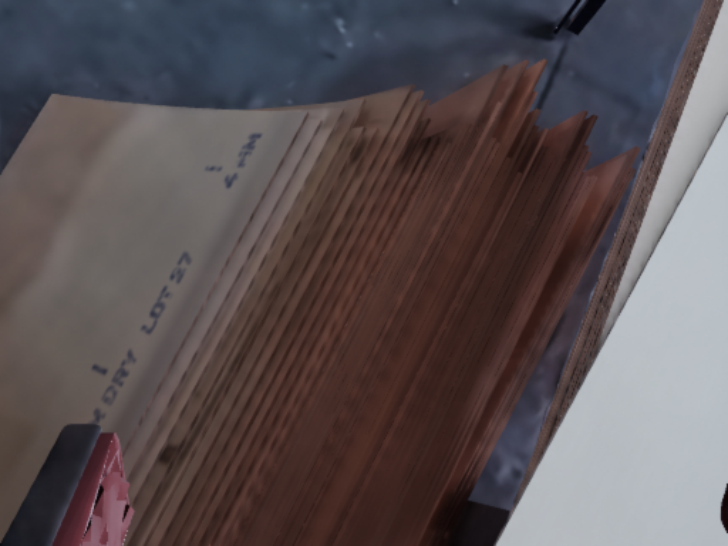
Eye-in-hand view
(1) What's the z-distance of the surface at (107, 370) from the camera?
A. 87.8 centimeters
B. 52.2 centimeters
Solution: A.
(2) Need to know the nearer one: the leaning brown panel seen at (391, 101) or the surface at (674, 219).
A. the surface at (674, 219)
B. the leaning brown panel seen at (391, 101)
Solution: A.
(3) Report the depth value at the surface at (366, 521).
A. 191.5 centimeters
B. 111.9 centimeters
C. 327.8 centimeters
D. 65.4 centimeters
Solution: D.
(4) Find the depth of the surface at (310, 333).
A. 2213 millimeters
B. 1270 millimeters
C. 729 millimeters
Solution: C.
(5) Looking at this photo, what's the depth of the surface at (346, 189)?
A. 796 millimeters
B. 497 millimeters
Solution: A.
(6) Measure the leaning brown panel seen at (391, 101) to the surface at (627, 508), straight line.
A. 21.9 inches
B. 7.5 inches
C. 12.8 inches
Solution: A.
